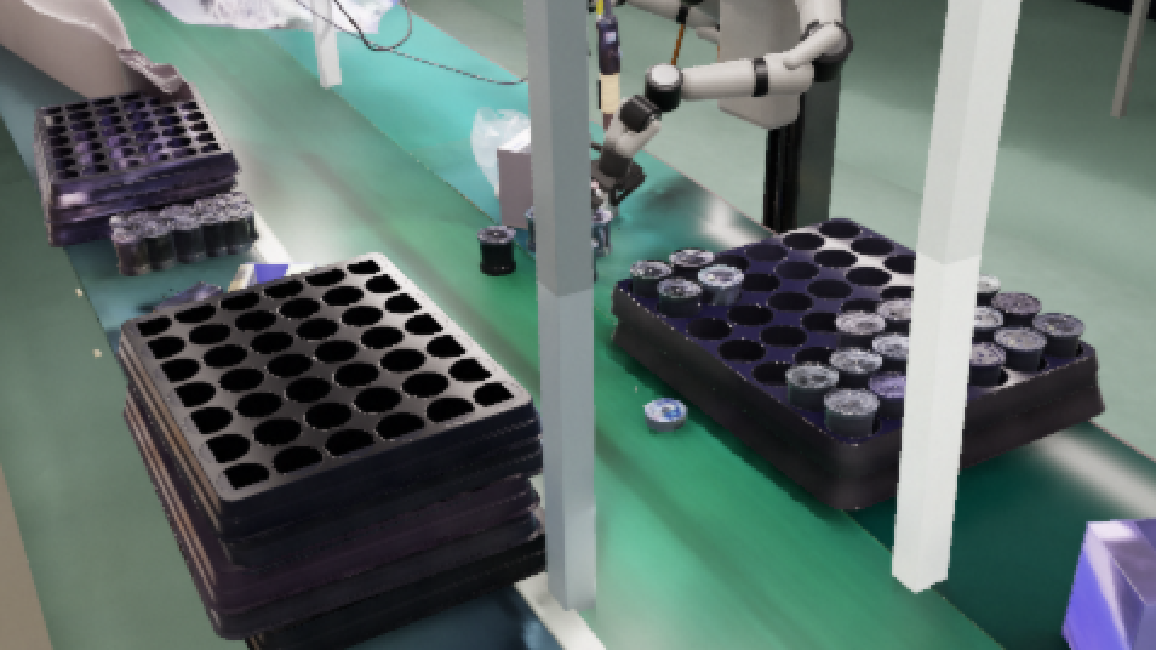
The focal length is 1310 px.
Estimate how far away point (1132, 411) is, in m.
3.341
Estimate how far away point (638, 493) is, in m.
1.872
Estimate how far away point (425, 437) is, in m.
1.571
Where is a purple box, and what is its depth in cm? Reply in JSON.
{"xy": [1145, 643], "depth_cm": 139.8}
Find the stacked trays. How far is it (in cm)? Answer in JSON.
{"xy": [83, 144], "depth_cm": 279.0}
